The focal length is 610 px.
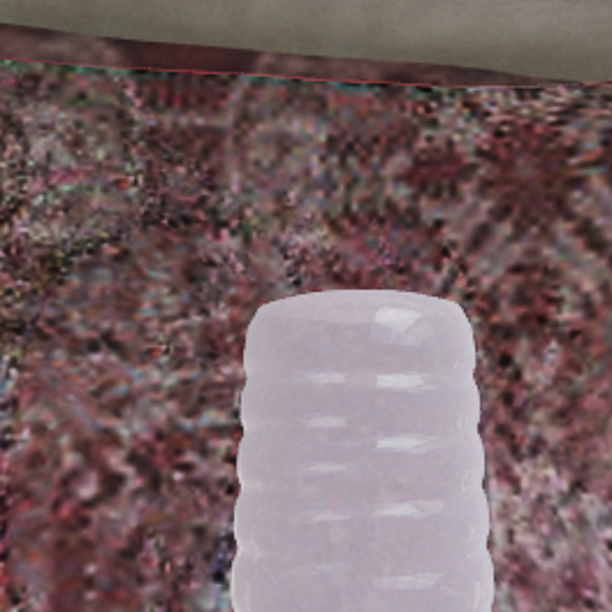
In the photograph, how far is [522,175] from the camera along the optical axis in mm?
188

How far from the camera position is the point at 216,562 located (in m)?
0.21

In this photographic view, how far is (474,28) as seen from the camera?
229 mm

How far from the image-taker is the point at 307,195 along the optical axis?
0.22m

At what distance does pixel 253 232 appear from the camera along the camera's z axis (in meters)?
0.22

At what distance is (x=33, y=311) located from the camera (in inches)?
8.19

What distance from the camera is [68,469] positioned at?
203 mm

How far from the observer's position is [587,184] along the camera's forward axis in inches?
7.05

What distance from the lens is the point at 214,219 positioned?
0.721 ft
